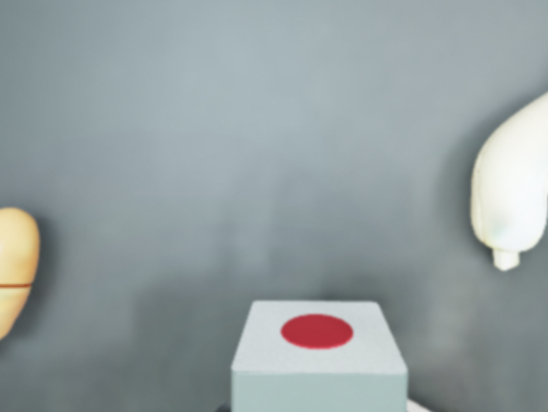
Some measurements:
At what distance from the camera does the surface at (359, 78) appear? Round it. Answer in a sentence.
It's about 17cm away.

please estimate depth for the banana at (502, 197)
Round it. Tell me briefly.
Looks like 15cm.

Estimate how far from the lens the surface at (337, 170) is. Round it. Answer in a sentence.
I'd estimate 18cm.

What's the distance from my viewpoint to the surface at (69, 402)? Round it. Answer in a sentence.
I'd estimate 21cm.

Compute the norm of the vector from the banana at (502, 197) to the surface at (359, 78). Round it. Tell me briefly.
Best guess: 8cm.

